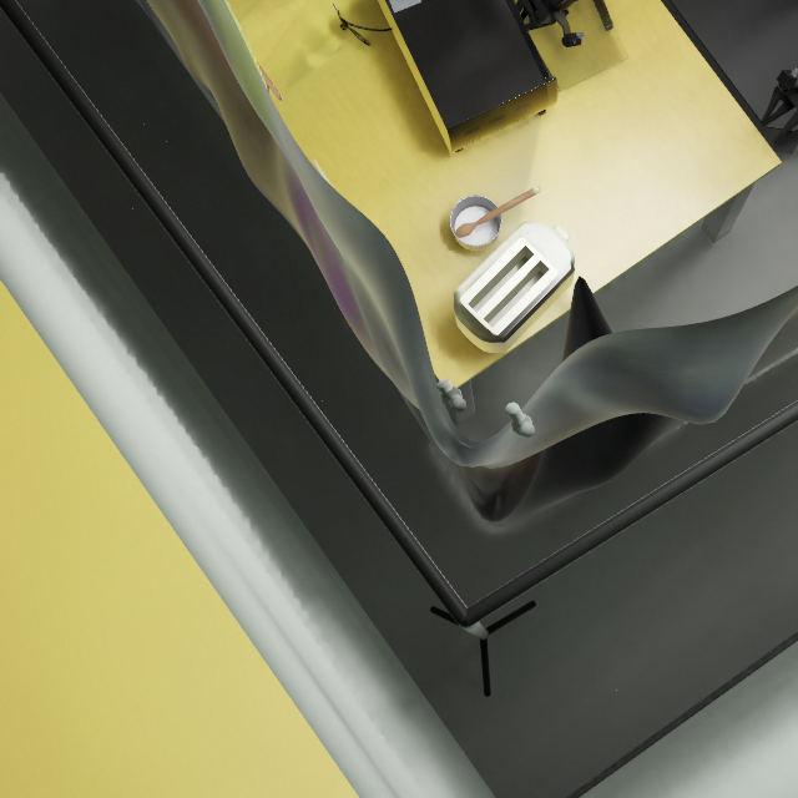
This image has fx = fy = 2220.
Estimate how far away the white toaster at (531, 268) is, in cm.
422.7
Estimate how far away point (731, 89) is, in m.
4.93
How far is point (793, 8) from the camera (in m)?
4.91
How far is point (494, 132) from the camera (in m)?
4.35
